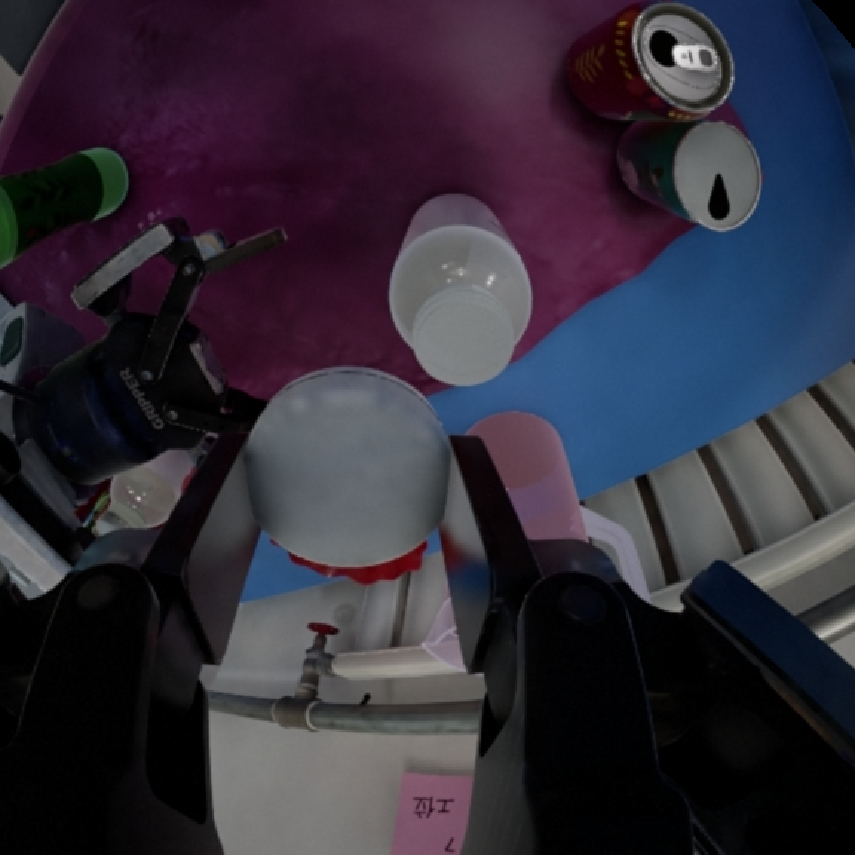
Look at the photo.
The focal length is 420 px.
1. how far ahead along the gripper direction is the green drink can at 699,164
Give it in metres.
0.121 m
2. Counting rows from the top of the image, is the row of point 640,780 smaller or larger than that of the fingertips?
Larger
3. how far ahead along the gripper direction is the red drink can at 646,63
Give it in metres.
0.099 m
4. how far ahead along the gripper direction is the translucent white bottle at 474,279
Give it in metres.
0.097 m
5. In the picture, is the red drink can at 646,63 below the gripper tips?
No
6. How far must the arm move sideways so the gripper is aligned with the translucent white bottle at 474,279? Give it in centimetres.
Right 4.6 cm
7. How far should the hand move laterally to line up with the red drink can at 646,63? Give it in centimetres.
Right 12.5 cm
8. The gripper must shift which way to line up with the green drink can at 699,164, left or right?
Right
